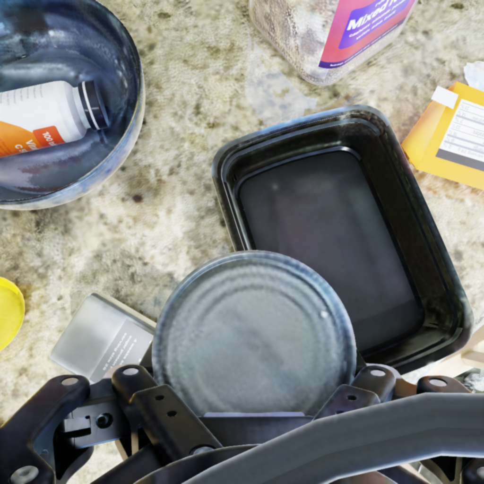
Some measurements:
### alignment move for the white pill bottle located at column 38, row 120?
6.3 inches left and 4.8 inches up

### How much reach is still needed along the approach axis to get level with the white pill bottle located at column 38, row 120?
5.8 inches

